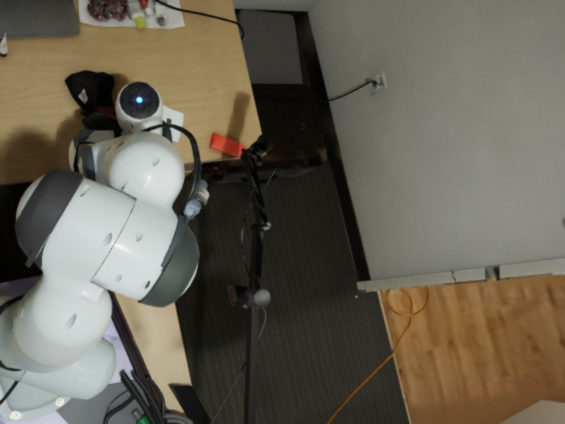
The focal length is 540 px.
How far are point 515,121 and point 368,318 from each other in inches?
47.00

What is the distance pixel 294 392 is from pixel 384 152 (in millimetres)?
1077

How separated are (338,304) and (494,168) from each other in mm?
996

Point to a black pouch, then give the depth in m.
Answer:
(84, 83), 1.311 m

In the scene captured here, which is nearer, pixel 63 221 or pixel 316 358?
pixel 63 221

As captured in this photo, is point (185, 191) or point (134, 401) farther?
point (185, 191)

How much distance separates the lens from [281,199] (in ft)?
7.975

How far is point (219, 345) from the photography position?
7.145 feet

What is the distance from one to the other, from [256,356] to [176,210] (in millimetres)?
1141

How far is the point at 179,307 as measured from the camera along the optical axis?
6.992ft

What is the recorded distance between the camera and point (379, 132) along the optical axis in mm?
2246

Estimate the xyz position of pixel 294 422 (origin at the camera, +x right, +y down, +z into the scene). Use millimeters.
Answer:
(51, 880, 2268)

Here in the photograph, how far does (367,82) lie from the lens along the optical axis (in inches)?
86.43

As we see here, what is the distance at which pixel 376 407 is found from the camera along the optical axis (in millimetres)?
2465

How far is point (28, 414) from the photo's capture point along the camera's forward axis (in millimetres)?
1114

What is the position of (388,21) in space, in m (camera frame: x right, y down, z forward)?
(0.413, -0.739, 2.104)

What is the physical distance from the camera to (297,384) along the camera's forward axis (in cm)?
230.5

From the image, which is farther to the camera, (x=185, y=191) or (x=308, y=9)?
(x=308, y=9)

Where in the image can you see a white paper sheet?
[130,23]
